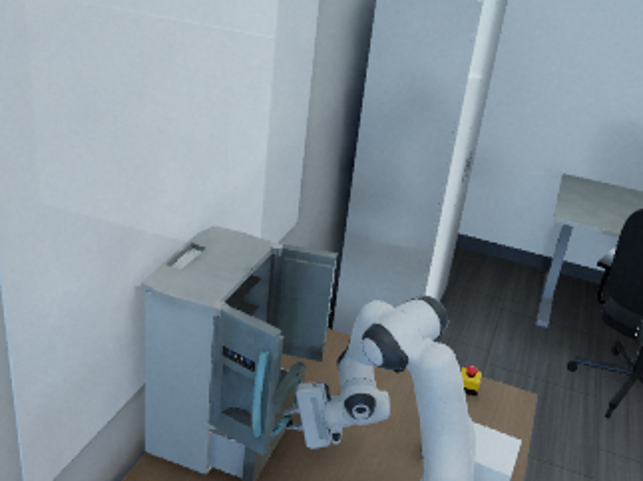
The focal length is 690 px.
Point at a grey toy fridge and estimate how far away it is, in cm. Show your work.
Location: (281, 289)
Edges: (198, 470), (252, 234)
Size in pixels = √((252 − 198)² + (470 − 234)²) = 242 px
Actual size ≈ 67.0 cm
Distance from the camera = focal length × actual size ÷ size in pixels = 690 × 67.0 ÷ 242 = 191.0 cm
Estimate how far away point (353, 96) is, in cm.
337.6
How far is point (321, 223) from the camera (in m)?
3.378
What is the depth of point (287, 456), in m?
2.029
